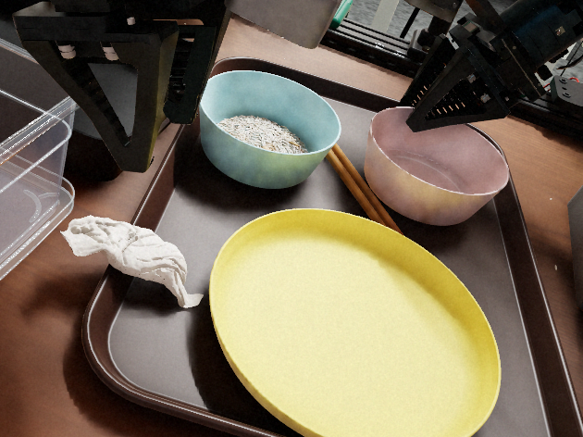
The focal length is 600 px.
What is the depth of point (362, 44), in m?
0.718
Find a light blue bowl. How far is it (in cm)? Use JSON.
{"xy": [271, 93], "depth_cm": 54.3}
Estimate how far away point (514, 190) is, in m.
0.539
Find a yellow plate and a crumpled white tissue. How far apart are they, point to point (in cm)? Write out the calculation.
Yellow plate: pixel (283, 326), depth ≈ 37.9 cm
Crumpled white tissue: pixel (112, 237), depth ≈ 36.6 cm
Difference in the image plane ≈ 12.0 cm
Depth difference = 37.9 - 36.6 = 1.3 cm
Distance = sqrt(difference in the image plane^2 + depth difference^2) = sqrt(12.0^2 + 1.3^2) = 12.1 cm
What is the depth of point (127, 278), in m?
0.382
